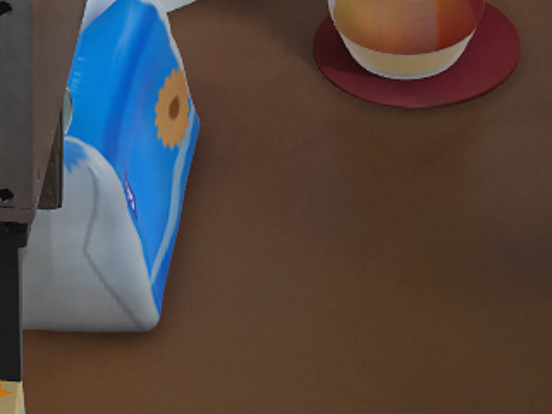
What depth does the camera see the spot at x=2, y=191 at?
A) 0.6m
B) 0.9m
B)
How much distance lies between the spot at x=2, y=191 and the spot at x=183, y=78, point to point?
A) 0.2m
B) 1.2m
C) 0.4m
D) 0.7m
C)
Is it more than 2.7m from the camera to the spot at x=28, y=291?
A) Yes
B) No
B)
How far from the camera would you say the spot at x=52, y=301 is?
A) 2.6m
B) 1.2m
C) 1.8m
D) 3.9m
B)
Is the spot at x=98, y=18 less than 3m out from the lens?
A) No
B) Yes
B)
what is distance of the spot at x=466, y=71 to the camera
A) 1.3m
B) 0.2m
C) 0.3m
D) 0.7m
A)
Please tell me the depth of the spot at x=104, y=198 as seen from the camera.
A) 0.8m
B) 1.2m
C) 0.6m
B)
